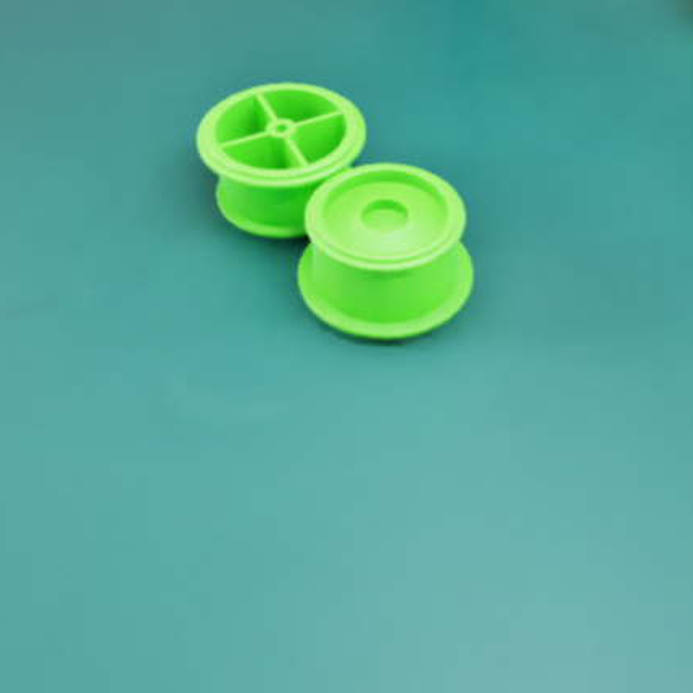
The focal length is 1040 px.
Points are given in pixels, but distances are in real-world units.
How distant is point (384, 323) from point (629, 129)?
0.07m

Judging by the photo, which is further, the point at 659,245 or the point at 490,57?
the point at 490,57

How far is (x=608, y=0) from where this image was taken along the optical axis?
0.23m

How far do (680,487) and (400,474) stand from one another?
3.8 centimetres

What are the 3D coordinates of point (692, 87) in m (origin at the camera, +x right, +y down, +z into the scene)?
(0.070, -0.052, 0.203)

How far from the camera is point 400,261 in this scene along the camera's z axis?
0.498 feet

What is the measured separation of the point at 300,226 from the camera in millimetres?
176

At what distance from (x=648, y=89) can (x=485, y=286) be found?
2.61 inches

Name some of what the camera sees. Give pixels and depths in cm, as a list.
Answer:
- green wheel hub (368,287): 15.6 cm

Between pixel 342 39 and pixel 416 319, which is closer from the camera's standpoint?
pixel 416 319

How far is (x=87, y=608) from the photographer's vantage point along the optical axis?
0.13 meters

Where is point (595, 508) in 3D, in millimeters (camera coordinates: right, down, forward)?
(33, 22, 141)

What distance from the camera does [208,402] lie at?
155mm

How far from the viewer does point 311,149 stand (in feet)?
0.59

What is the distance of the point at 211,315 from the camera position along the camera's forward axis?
0.17 metres

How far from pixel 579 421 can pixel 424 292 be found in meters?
0.03

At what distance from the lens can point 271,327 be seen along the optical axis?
16.4 centimetres
